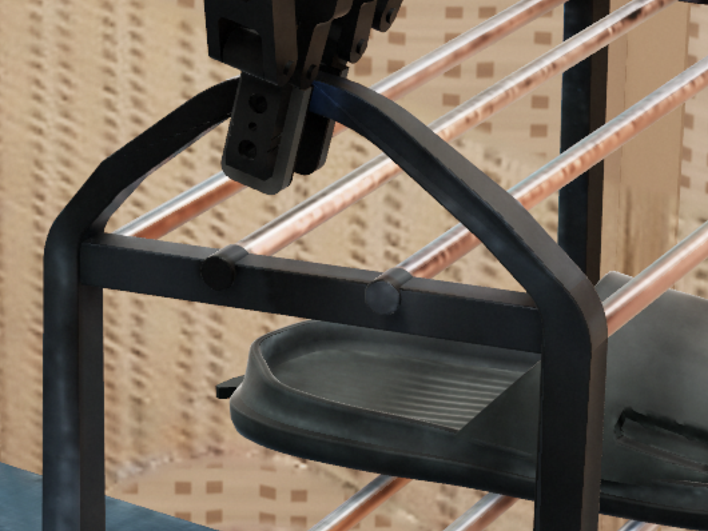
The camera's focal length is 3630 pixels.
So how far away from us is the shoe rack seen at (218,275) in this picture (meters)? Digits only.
1.15

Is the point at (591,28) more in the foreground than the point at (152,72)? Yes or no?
Yes.

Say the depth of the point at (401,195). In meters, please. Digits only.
2.27

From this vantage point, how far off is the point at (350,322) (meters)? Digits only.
1.13

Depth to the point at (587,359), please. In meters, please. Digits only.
1.10

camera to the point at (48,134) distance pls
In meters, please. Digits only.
2.28

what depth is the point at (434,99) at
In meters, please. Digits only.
2.25

